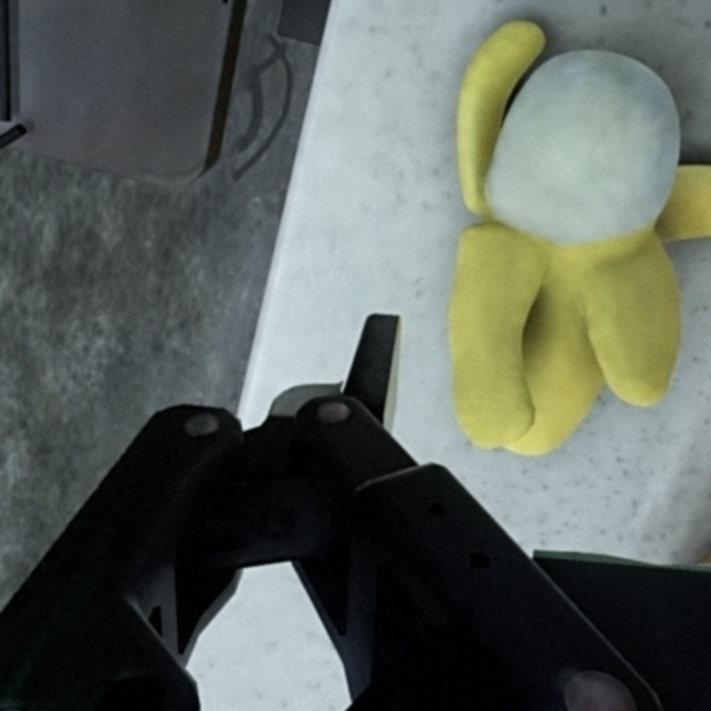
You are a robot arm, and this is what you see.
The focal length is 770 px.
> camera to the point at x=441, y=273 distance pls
259 mm
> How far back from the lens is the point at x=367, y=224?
255 mm
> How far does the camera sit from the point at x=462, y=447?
289 mm
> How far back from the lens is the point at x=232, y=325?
1276 mm
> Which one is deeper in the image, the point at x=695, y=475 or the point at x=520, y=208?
the point at x=695, y=475
